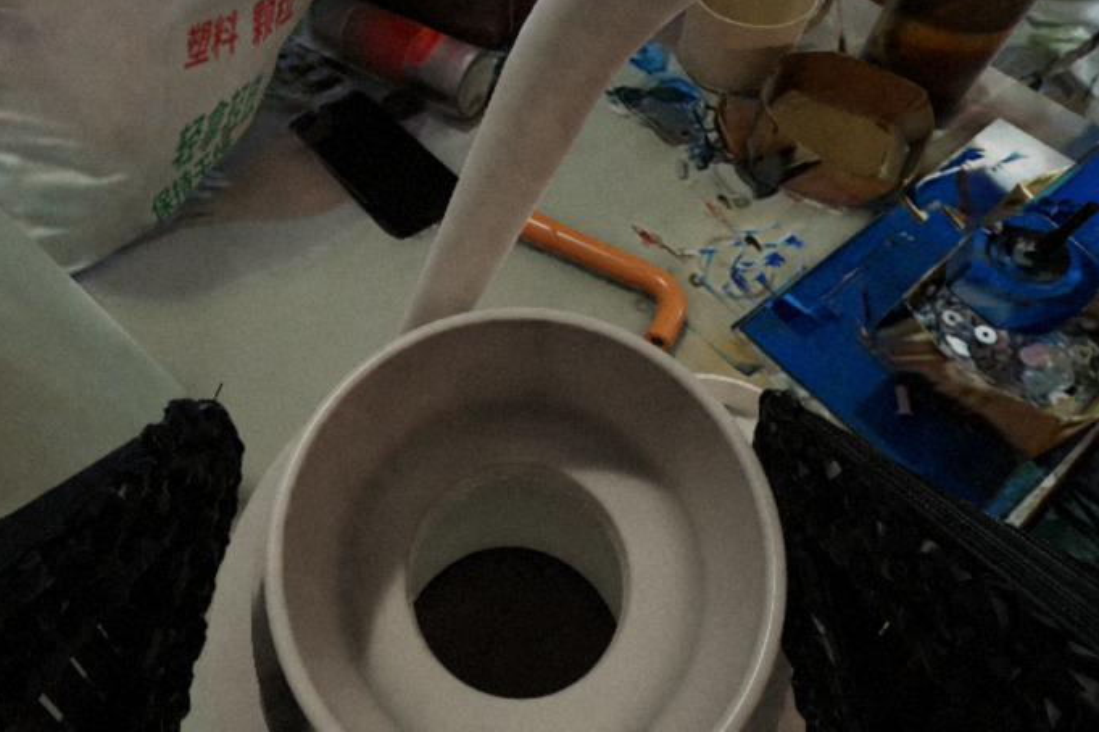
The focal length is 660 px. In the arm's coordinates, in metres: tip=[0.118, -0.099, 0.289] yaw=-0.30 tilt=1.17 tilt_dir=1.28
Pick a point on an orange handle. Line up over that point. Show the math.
Orange handle: at (669, 318)
Going straight down, the gripper lands at: (502, 636)
Offset right in the image ≈ 0.128 m
Offset up in the image ≈ 0.215 m
Image right, in the arm's axes = (cos(yaw), sin(yaw)) = (cos(-0.30), sin(-0.30)) = (0.955, -0.296)
Image up, in the arm's axes = (-sin(yaw), cos(yaw)) = (0.296, 0.955)
Move = offset right * image right + offset up * image up = 0.128 * (0.955, -0.296) + 0.215 * (0.296, 0.955) = (0.186, 0.167) m
New position = tip + move = (0.118, -0.099) + (0.186, 0.167) = (0.304, 0.068) m
Distance to move = sqrt(0.186^2 + 0.167^2) = 0.250 m
Lined up already (within 0.02 m)? 0.250 >= 0.02, so no
